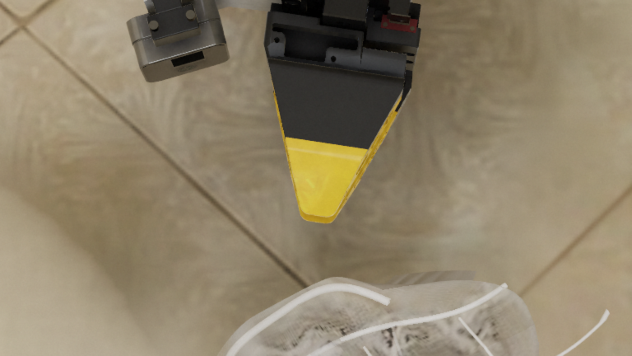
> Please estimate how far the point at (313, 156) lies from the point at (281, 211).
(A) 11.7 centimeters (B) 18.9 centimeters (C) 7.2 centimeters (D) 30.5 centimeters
(A)
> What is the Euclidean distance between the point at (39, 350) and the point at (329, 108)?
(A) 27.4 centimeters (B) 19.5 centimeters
(B)
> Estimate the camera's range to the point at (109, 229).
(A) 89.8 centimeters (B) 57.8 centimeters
(A)
